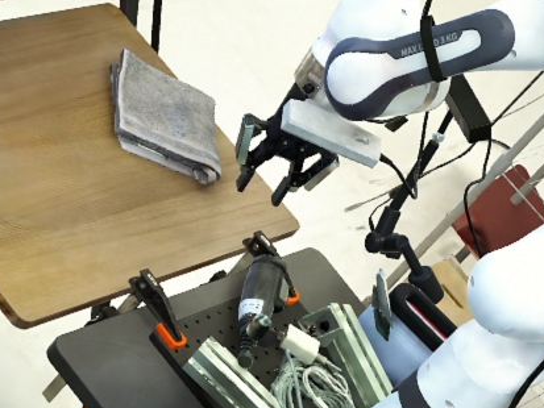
[request] Report the depth value at the coiled gray cable seen at 341,402. Report lengths in cm.
[reply] Around 283 centimeters.
[request] What's the distance from my viewpoint to the white power adapter seen at 297,348 (cm)?
[reply] Around 284 centimeters.
[request] Distance, pixel 45,267 to the gray folded towel seen at 173,123 (cm)?
[reply] Around 43 centimeters.
[request] distance from camera to the gray folded towel seen at 173,123 (cm)?
[reply] Around 306 centimeters.
